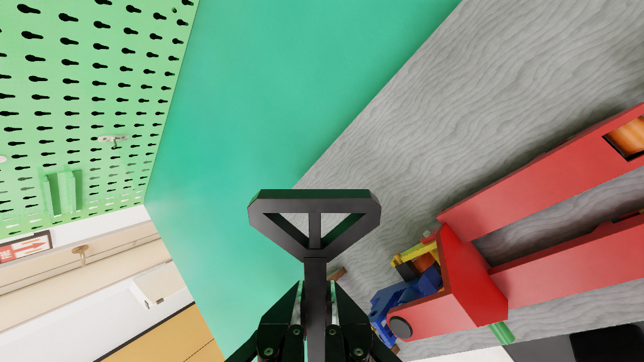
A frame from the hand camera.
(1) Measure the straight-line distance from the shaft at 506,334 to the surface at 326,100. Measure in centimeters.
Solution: I get 38.8 cm.
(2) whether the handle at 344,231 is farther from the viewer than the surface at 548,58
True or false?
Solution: false
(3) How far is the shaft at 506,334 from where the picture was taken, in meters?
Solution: That's 0.229 m.
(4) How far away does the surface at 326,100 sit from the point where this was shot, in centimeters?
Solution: I'd say 43.6 cm.
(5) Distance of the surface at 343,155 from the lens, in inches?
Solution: Maybe 13.6 in.
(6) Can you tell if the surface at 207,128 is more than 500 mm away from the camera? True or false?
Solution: true
